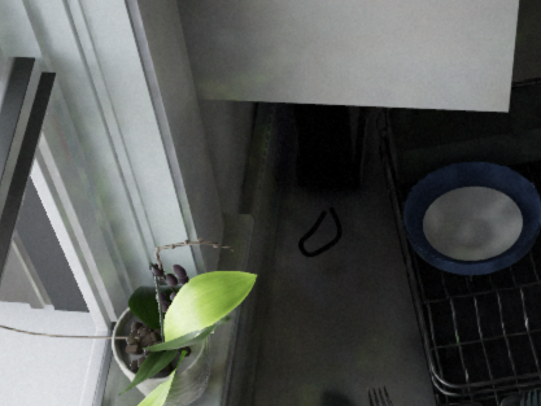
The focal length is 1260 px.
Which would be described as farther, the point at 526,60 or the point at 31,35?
the point at 526,60

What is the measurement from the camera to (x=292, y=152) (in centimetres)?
184.3

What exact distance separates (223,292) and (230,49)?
239 millimetres

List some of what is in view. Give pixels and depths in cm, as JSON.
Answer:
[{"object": "potted orchid", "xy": [144, 337], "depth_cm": 128.7}, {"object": "bowl", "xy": [481, 210], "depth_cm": 166.4}]

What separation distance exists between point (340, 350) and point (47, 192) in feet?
2.12

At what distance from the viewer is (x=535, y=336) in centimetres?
162.2

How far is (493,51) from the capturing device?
119.3 centimetres

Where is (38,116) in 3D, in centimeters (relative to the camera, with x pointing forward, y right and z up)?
(102.1, -18.7, 7.0)

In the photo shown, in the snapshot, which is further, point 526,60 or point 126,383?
point 526,60

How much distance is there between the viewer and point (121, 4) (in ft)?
3.27

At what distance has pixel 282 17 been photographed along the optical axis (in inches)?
46.89

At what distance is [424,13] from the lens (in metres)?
1.16

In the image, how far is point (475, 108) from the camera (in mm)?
1272

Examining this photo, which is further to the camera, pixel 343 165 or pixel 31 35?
pixel 343 165

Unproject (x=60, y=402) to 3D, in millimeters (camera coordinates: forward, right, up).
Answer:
(1370, -227, -216)

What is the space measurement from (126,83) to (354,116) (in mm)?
701

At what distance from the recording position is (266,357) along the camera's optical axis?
5.480 ft

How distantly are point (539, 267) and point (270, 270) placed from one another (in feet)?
1.20
